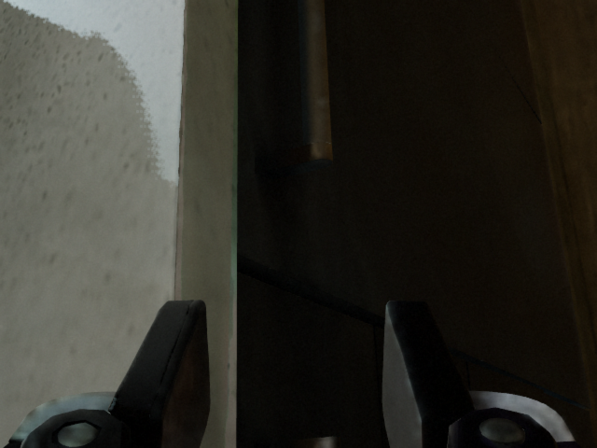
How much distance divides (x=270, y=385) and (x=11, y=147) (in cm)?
15.8

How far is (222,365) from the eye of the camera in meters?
0.25

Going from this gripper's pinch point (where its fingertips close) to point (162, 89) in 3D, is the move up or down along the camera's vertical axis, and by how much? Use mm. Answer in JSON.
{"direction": "up", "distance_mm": 73}

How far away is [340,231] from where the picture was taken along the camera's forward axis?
1.277ft

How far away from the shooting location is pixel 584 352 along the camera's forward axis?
3.352ft

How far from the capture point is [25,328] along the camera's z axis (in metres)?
0.27

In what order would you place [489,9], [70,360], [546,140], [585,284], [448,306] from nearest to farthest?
[70,360], [448,306], [489,9], [585,284], [546,140]

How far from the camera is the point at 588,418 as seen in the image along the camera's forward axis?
0.89 m

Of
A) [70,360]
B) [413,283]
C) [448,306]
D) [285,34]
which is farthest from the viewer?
[448,306]

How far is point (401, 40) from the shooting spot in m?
0.56

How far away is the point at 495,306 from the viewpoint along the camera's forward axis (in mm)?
625

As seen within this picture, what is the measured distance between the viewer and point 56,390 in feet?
0.83

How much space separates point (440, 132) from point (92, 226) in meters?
0.39

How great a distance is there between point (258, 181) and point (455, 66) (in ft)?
1.38

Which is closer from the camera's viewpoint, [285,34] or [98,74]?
[98,74]

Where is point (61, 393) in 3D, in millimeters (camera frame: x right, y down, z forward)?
(-85, 61, 252)

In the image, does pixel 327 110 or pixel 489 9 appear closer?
pixel 327 110

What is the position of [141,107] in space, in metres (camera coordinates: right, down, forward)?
(-0.062, -0.046, 0.275)

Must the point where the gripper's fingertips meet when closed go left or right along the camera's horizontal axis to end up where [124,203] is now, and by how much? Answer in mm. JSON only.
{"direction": "left", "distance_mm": 65}

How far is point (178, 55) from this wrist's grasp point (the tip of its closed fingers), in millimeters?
179

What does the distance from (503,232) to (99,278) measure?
0.53 meters

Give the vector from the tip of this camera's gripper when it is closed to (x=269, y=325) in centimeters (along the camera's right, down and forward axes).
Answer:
(-1.3, 2.4, 19.2)

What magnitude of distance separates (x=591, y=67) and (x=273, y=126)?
3.127 feet

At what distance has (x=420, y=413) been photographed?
0.09m

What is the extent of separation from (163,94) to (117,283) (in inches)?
2.93

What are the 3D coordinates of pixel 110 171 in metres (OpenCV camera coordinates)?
(-0.073, -0.021, 0.274)

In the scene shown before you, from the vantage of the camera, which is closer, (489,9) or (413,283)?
(413,283)
